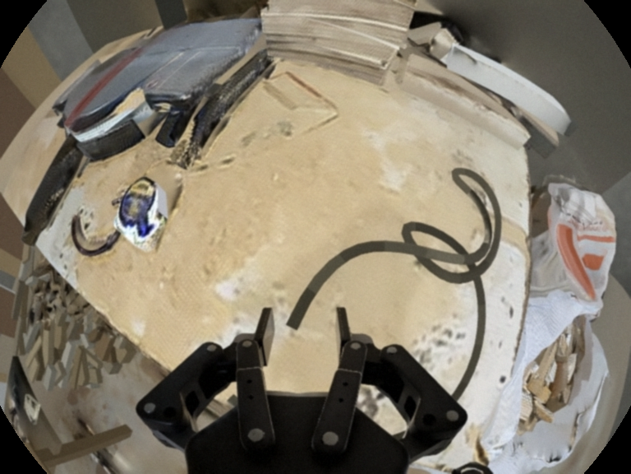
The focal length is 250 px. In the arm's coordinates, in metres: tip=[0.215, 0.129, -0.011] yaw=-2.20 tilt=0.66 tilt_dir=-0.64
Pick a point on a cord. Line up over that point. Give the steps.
Cord: at (293, 320)
Going straight down, the gripper lands at: (305, 319)
Offset right in the image: about -0.009 m
Offset up in the image: about -0.001 m
Image right, in the arm's axes = (cos(yaw), sin(yaw)) = (cos(-2.20), sin(-2.20)) = (-0.589, -0.808)
Image up, in the arm's axes = (-sin(yaw), cos(yaw)) = (0.808, -0.589)
Move = offset right * image right + offset up * image up = -0.009 * (-0.589, -0.808) + (-0.001) * (0.808, -0.589) = (0.004, 0.008) m
Target = tip + move = (0.215, 0.129) + (0.004, 0.008) = (0.219, 0.137) m
Length of the move = sqrt(0.004^2 + 0.008^2) = 0.009 m
Already lined up (within 0.02 m)? 0.009 < 0.02, so yes
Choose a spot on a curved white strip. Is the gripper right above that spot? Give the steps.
Curved white strip: at (520, 95)
Going straight down, the gripper lands at: (305, 319)
Offset right in the image: about 0.327 m
Offset up in the image: about 0.286 m
Image right, in the arm's axes = (cos(yaw), sin(yaw)) = (cos(-2.20), sin(-2.20)) = (-0.589, -0.808)
Image up, in the arm's axes = (-sin(yaw), cos(yaw)) = (0.808, -0.589)
Move = offset right * image right + offset up * image up = 0.327 * (-0.589, -0.808) + 0.286 * (0.808, -0.589) = (0.038, -0.433) m
Target = tip + move = (0.215, 0.129) + (0.038, -0.433) = (0.253, -0.304) m
Length of the move = sqrt(0.038^2 + (-0.433)^2) = 0.435 m
Lined up (within 0.02 m)? 0.435 >= 0.02, so no
